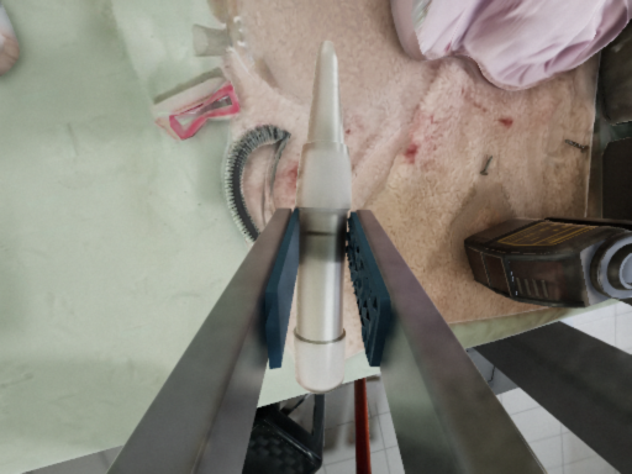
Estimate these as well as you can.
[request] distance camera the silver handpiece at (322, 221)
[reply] 3.4 inches
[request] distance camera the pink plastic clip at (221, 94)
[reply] 8.9 inches
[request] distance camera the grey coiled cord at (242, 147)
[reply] 8.9 inches
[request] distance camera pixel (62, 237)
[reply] 9.5 inches
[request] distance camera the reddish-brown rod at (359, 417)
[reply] 31.4 inches
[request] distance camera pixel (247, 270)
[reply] 2.0 inches
